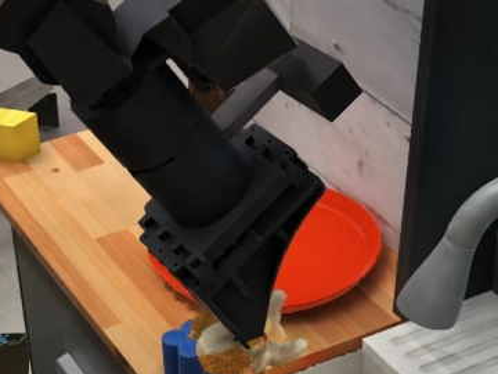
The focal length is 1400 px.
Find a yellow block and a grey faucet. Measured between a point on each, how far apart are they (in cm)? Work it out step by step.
Yellow block: at (2, 137), depth ≈ 126.7 cm
Grey faucet: at (447, 280), depth ≈ 81.9 cm
Difference in the image plane ≈ 33.0 cm
Depth difference = 126.7 - 81.9 = 44.8 cm
Total distance = sqrt(difference in the image plane^2 + depth difference^2) = sqrt(33.0^2 + 44.8^2) = 55.6 cm
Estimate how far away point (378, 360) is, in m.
1.02
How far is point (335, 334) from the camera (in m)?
1.04
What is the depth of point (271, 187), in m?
0.81
